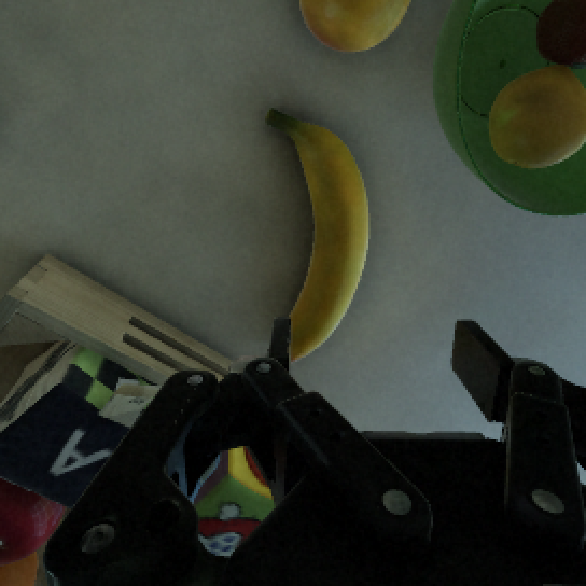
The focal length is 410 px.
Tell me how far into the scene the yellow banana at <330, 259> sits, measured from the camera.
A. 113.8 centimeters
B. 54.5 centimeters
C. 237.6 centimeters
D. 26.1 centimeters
D
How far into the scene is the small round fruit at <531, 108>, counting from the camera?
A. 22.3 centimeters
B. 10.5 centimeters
A
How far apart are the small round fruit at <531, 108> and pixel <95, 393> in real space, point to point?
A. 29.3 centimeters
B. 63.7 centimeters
A
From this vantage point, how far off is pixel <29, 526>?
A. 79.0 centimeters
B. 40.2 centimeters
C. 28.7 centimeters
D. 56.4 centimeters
C
